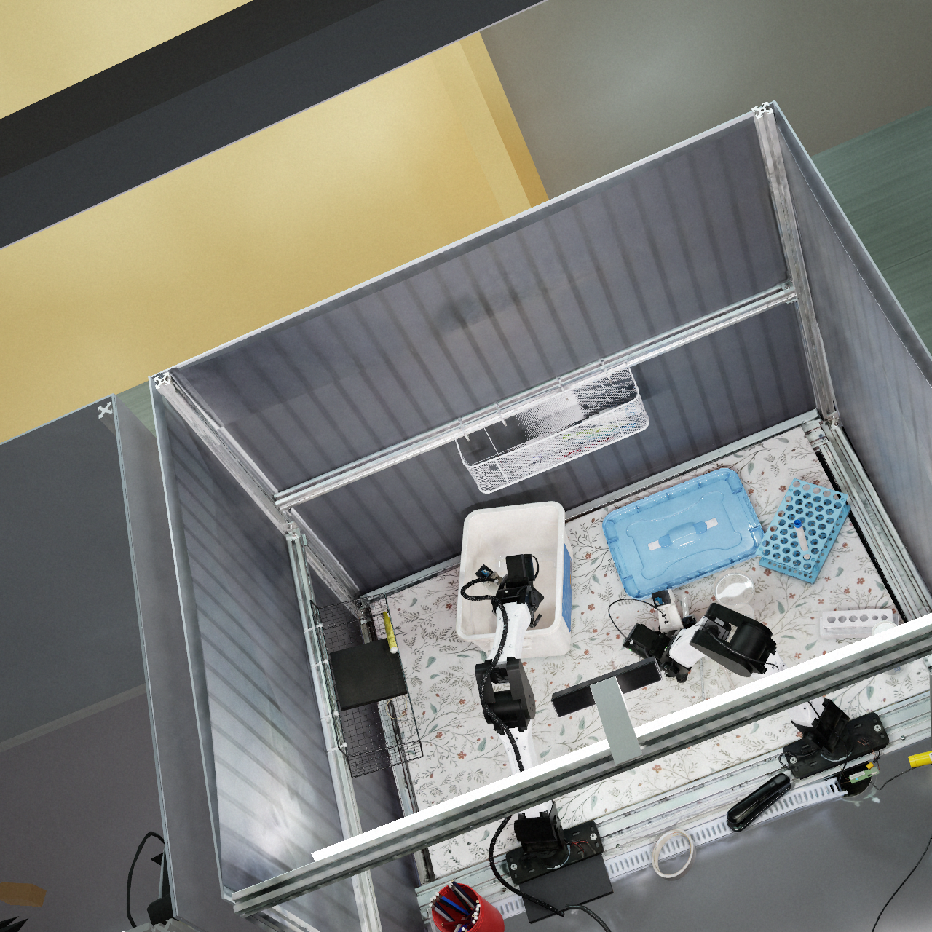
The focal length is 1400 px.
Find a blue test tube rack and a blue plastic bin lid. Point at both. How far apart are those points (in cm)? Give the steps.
Blue test tube rack: pixel (767, 535), depth ≈ 304.7 cm
Blue plastic bin lid: pixel (657, 547), depth ≈ 317.8 cm
Difference across the image ≈ 22.6 cm
Depth difference = 317.8 - 304.7 = 13.1 cm
Distance = √(difference across the image² + depth difference²) = √(22.6² + 13.1²) = 26.1 cm
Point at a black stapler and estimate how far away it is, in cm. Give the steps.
Pixel: (741, 820)
Opposite edges: (728, 826), (787, 776)
Size in pixels = √((787 - 728)² + (826 - 776)²) = 77 px
Real size ≈ 15.5 cm
Distance = focal length · real size / size in pixels = 1400 · 15.5 / 77 = 281.8 cm
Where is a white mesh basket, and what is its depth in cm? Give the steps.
Pixel: (533, 453)
Opposite edges: (540, 400), (565, 462)
Size in pixels = √((565 - 540)² + (462 - 400)²) = 67 px
Real size ≈ 14.4 cm
Distance = focal length · real size / size in pixels = 1400 · 14.4 / 67 = 300.9 cm
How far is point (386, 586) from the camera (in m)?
3.401
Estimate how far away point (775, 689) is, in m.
1.936
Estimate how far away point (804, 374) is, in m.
3.158
